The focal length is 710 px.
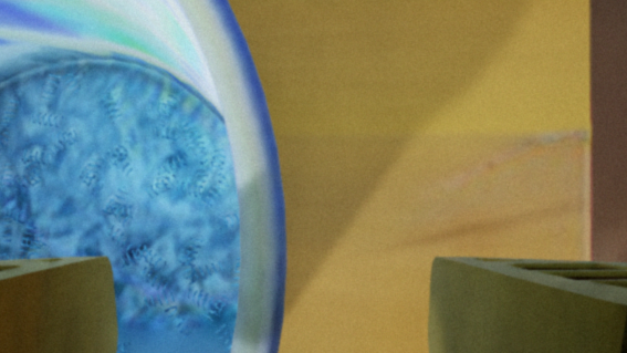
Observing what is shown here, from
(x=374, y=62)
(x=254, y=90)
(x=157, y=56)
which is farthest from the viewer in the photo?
(x=374, y=62)

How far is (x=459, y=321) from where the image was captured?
82 millimetres

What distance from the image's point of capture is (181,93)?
212 mm

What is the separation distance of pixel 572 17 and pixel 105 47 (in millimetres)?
138

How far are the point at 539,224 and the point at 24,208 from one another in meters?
0.15

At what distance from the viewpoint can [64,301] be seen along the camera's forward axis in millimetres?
76

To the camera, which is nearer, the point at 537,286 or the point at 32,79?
the point at 537,286

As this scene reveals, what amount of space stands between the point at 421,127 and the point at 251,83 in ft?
0.39

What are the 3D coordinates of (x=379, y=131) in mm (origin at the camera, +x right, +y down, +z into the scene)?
(20, -14, 218)

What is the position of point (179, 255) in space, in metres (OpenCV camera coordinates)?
(-0.039, 0.023, 0.205)

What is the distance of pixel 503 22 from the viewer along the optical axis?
0.21 m

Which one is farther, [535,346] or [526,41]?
[526,41]

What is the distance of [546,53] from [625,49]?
1.756 ft

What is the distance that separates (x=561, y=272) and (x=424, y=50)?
0.524 ft

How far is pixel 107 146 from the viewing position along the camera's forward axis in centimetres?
21.1

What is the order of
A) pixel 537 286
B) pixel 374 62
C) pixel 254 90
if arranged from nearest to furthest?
1. pixel 537 286
2. pixel 254 90
3. pixel 374 62

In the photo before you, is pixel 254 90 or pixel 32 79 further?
pixel 32 79

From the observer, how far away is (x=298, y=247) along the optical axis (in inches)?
8.61

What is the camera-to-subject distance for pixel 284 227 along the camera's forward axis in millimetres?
103

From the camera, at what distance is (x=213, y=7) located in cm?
10.6

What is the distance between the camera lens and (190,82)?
0.20m

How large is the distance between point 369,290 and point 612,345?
0.17 metres

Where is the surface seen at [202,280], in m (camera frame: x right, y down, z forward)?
(-0.032, 0.030, 0.203)
